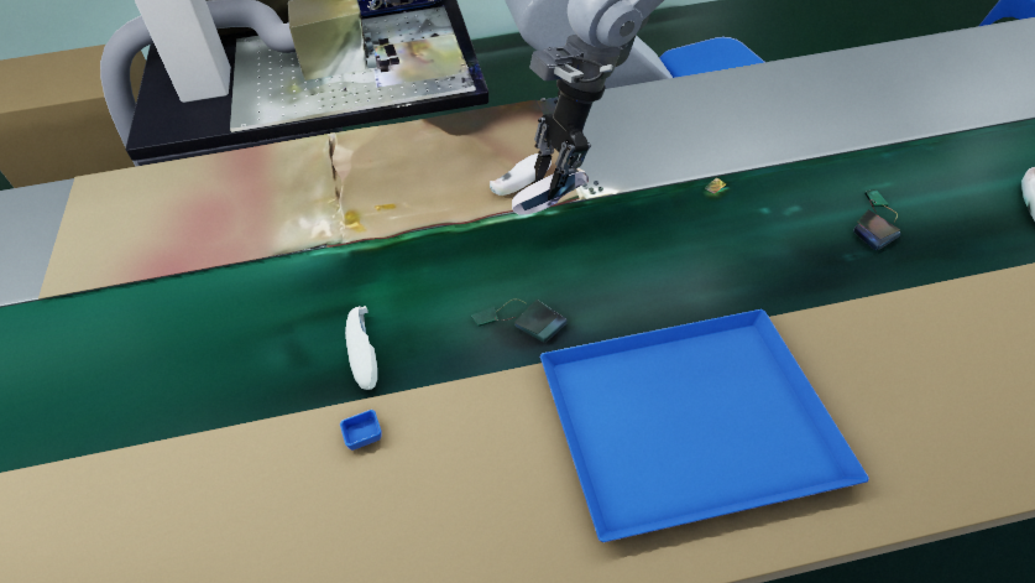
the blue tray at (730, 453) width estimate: 34 centimetres
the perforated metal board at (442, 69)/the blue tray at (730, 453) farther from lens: the perforated metal board
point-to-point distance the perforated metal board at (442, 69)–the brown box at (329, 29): 25 centimetres
